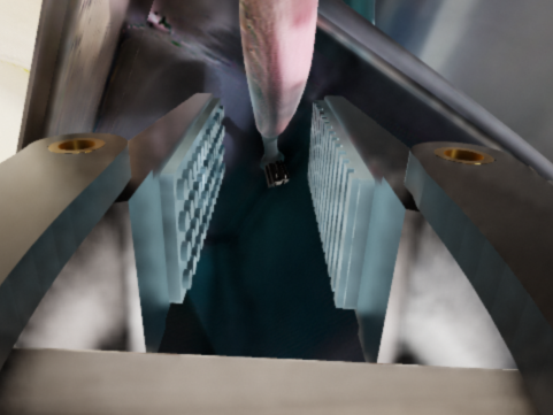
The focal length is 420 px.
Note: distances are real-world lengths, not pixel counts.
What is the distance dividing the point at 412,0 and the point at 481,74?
125 millimetres

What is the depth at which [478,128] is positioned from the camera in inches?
3.17

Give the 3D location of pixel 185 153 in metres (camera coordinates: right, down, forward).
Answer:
(-0.014, -0.009, 0.066)

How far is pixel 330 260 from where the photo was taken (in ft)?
0.243

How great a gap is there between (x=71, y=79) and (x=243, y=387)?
0.214 ft

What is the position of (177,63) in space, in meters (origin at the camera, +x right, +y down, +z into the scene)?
(-0.039, -0.057, 0.164)

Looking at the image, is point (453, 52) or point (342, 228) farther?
point (453, 52)

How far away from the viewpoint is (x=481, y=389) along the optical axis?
0.024 metres

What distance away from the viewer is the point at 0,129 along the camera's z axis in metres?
0.184

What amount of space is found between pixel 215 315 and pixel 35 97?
0.521 feet

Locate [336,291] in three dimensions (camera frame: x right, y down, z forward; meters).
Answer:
(0.009, 0.013, 0.067)

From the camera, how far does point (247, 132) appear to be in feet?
0.629

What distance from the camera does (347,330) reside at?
0.153 m

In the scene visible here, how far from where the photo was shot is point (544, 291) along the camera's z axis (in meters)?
0.024

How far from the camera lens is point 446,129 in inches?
5.27

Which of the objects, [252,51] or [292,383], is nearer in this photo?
[292,383]

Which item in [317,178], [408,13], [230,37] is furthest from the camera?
[408,13]

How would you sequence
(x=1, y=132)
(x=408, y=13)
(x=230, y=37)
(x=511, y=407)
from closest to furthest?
(x=511, y=407) < (x=230, y=37) < (x=1, y=132) < (x=408, y=13)

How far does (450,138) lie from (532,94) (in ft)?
0.110

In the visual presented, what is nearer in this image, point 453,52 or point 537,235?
point 537,235

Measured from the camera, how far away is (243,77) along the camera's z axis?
174mm

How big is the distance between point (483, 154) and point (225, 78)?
14.1 cm

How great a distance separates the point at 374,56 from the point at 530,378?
0.055 meters
